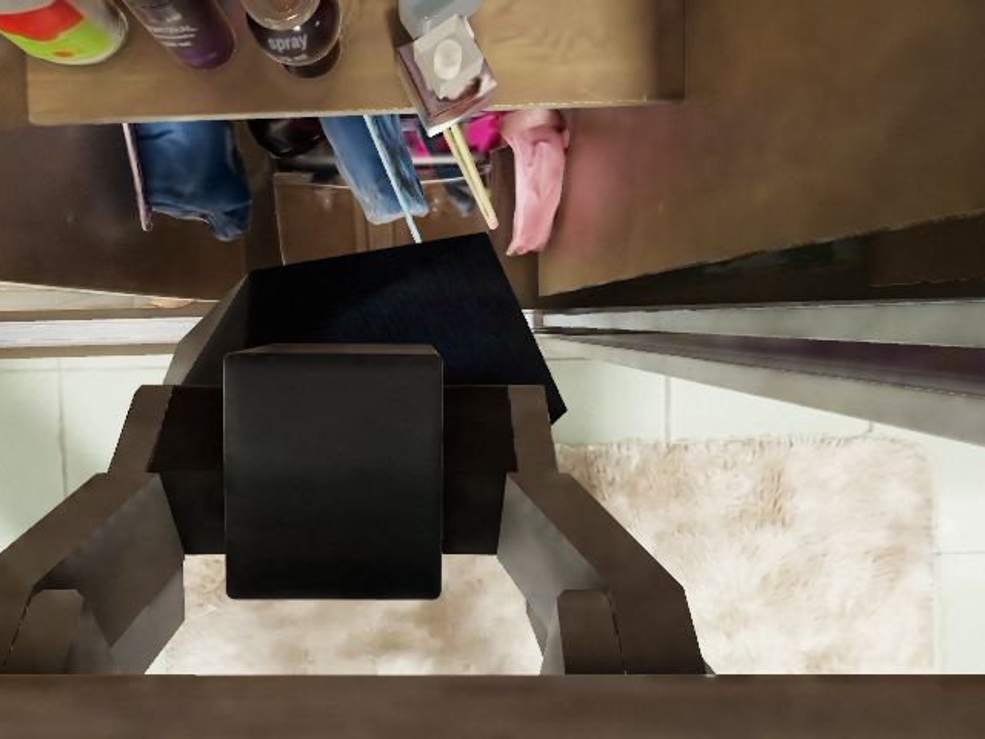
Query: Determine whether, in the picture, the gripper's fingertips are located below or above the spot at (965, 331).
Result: The gripper's fingertips appear below the spot at (965, 331) in the picture.
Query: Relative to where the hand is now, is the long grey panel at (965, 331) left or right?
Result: The long grey panel at (965, 331) lies to the gripper's right.
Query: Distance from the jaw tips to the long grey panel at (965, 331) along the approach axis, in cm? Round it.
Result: Looking down the gripper's axis, the fingertips are behind the long grey panel at (965, 331) by 15 cm.
